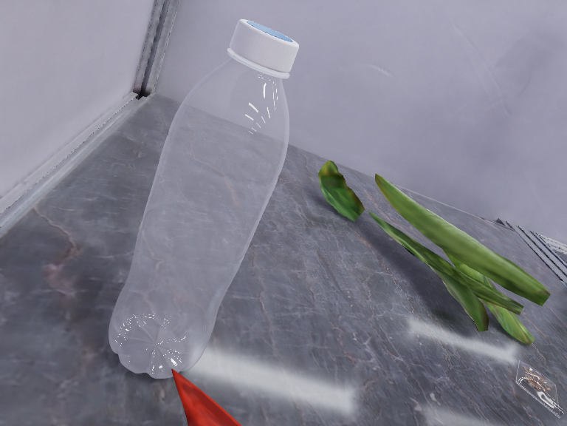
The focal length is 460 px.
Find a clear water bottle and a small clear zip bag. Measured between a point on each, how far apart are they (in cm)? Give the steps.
Clear water bottle: pixel (219, 174), depth ≈ 21.3 cm
Small clear zip bag: pixel (526, 380), depth ≈ 41.7 cm
Gap in the image plane ≈ 30.1 cm
Depth gap = 41.7 − 21.3 = 20.4 cm
Total distance = √(gap in the image plane² + depth gap²) = √(30.1² + 20.4²) = 36.4 cm
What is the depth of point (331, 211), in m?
0.609
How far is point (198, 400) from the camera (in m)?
0.240
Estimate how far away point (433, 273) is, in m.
0.570
